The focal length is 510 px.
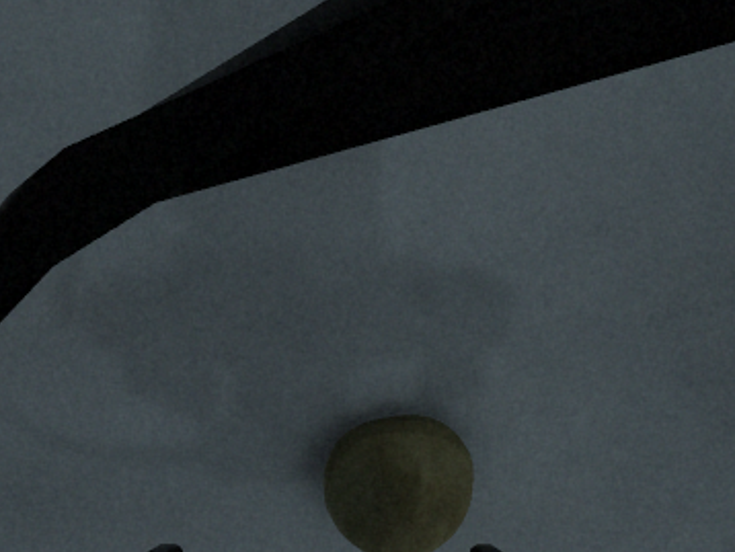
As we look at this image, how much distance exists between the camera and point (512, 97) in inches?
1.17

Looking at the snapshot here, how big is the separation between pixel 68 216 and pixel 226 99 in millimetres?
13

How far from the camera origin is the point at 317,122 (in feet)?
0.10

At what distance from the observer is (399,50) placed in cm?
2.7

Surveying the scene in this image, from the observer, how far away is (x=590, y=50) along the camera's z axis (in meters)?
0.03

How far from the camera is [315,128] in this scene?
0.03 metres

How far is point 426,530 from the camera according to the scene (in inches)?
6.71

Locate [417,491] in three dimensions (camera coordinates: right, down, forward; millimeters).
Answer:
(17, 78, 174)

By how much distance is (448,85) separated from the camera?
0.096ft

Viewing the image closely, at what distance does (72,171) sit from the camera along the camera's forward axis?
0.103ft

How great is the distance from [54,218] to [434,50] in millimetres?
25

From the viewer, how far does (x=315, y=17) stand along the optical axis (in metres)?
0.03

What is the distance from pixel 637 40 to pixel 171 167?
25 millimetres

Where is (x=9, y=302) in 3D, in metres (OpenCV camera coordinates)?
(-0.027, 0.002, 0.036)

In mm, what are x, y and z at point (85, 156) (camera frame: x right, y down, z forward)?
(-17, -7, 31)
